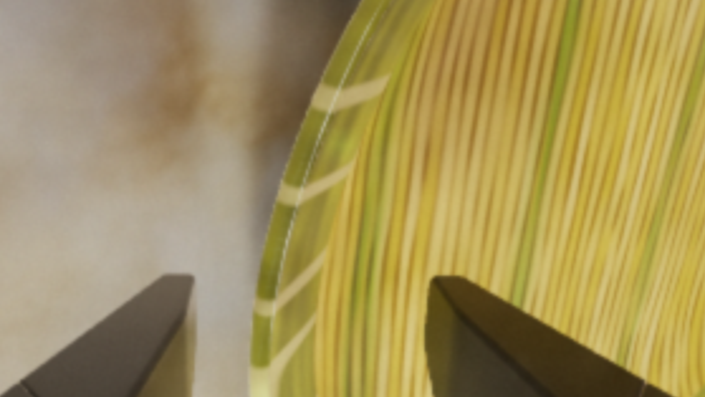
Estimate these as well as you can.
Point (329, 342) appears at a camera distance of 5.1 inches.
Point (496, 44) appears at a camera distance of 4.9 inches.
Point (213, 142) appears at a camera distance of 5.1 inches.
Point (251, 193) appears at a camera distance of 5.3 inches.
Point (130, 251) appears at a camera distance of 5.0 inches.
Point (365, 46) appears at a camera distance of 3.8 inches.
